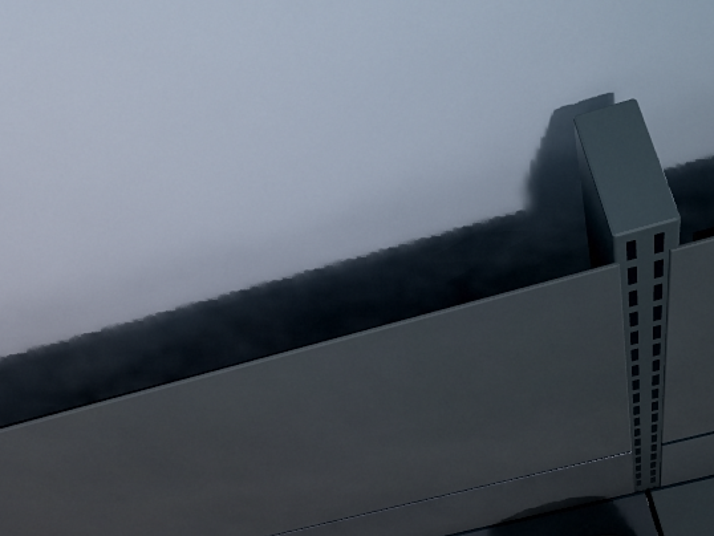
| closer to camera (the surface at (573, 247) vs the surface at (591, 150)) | The surface at (591, 150) |
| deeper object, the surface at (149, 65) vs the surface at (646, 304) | The surface at (646, 304) |
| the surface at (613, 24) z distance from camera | 0.370 m |
